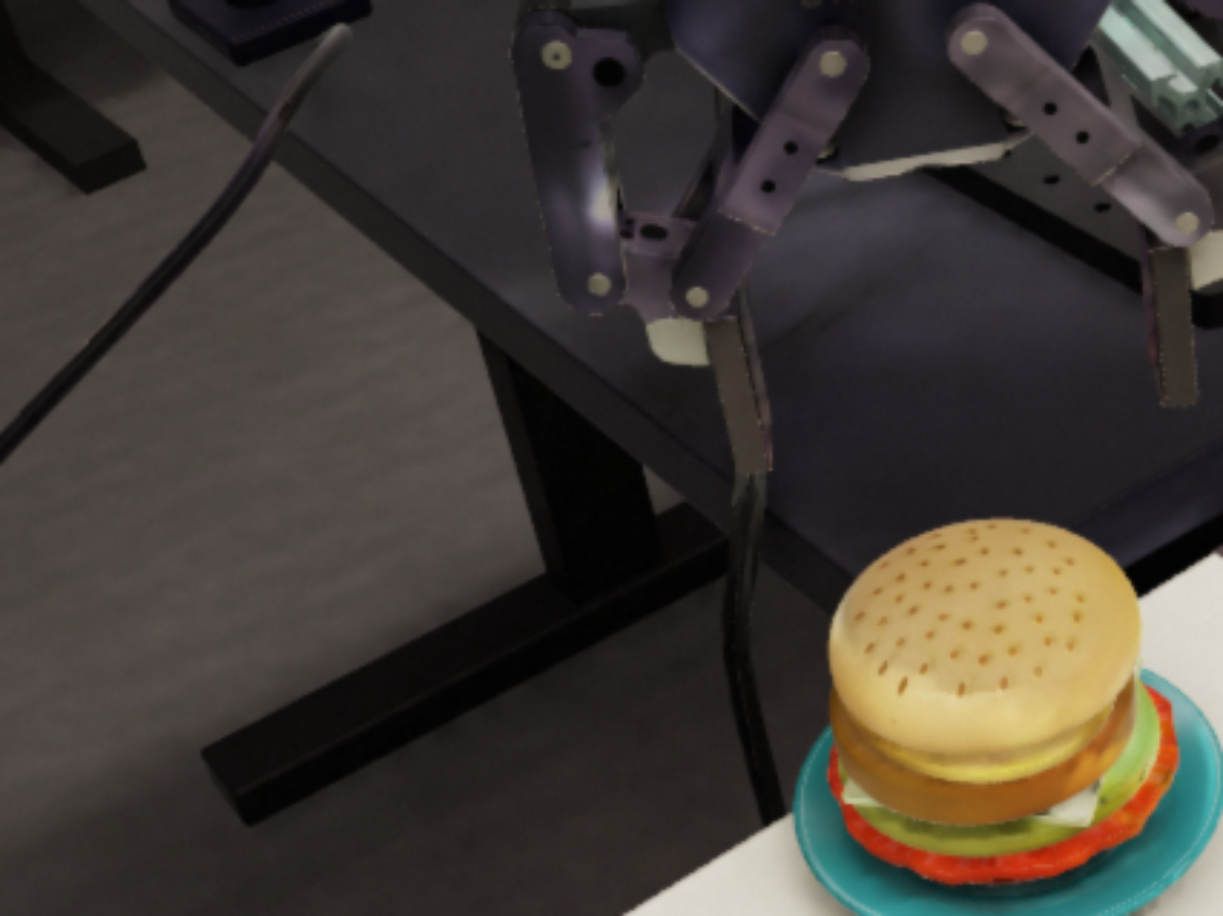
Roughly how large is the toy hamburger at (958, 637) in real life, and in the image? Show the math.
True size ≈ 6.7 cm
Endpoints: (830, 637), (1141, 637)
Size in pixels = 1141 − 830 = 311 px
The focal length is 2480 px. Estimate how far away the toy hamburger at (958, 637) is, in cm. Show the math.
Depth = focal length × true size ÷ size in pixels = 2480 × 6.7 ÷ 311 = 53.4 cm
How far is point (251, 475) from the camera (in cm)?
214.0
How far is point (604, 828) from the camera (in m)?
1.727
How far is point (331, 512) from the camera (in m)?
2.078
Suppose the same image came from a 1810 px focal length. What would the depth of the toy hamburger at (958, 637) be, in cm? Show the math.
Depth = focal length × true size ÷ size in pixels = 1810 × 6.7 ÷ 311 = 39.0 cm
